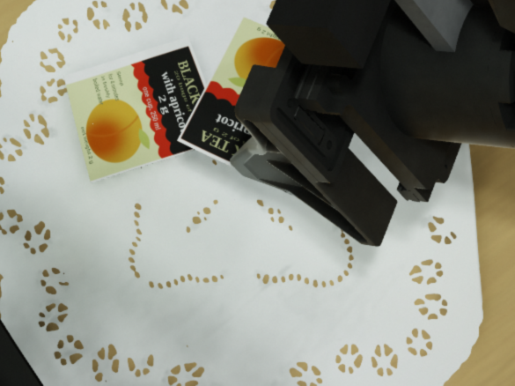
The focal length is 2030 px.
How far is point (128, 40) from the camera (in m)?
0.928
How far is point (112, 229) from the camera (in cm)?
89.0
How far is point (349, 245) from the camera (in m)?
0.895
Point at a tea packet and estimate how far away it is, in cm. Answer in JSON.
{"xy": [113, 129], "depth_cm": 90.4}
